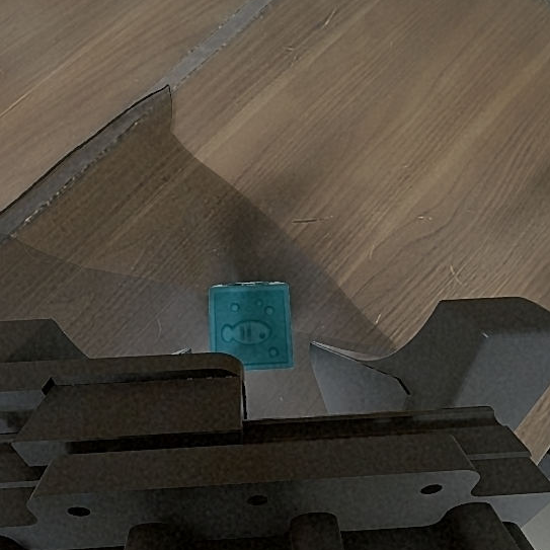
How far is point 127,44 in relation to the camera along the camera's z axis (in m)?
0.199

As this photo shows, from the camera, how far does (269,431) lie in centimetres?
4.1

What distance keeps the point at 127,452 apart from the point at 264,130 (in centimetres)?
25.4

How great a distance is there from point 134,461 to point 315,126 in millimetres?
269

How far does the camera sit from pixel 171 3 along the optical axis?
203mm

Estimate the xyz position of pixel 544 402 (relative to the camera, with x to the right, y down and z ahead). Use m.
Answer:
(0.225, 0.098, 0.258)

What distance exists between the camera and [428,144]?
242 mm

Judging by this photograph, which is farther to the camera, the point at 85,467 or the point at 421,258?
the point at 421,258

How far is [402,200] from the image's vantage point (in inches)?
9.41

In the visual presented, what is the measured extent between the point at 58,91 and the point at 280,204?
0.250 metres

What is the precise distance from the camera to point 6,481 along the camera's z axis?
3.3 cm

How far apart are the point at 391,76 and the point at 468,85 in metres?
0.081

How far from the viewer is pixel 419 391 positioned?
7.0cm

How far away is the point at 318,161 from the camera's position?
8.97 inches

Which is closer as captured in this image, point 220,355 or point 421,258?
point 220,355

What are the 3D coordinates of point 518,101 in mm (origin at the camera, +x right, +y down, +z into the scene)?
(247, -187, 253)
